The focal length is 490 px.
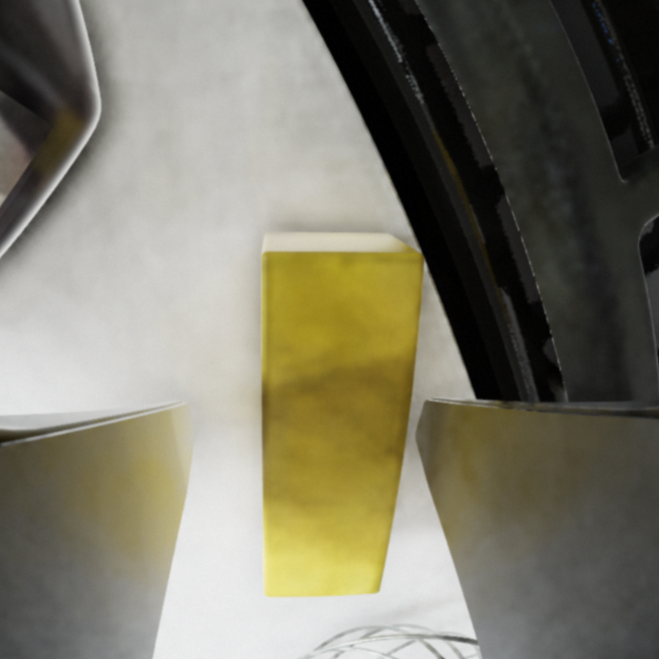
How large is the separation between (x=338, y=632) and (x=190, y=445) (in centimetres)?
10.5

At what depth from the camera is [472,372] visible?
197 mm

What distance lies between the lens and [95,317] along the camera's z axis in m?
0.105

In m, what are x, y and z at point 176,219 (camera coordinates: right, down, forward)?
(-0.033, -0.024, 0.100)

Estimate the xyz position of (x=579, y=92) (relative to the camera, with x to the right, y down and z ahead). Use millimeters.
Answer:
(42, -37, 66)

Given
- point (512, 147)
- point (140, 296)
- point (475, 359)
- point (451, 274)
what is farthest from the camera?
point (475, 359)

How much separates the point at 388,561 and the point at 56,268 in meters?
0.125

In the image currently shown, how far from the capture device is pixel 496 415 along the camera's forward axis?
0.221 feet

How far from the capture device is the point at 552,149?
2.77 inches

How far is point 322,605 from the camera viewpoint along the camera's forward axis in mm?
143

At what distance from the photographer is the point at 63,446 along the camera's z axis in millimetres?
37

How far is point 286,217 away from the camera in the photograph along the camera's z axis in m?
0.103

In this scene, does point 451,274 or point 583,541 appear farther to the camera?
point 451,274

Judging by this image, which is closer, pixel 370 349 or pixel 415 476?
pixel 370 349

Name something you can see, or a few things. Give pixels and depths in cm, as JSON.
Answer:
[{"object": "metal whisk", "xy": [303, 658], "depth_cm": 11.5}, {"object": "yellow block", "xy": [358, 313], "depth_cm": 8.3}]

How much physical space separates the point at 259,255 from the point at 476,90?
5.7 centimetres

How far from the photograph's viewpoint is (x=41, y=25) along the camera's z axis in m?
0.061

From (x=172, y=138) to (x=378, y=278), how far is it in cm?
5.4
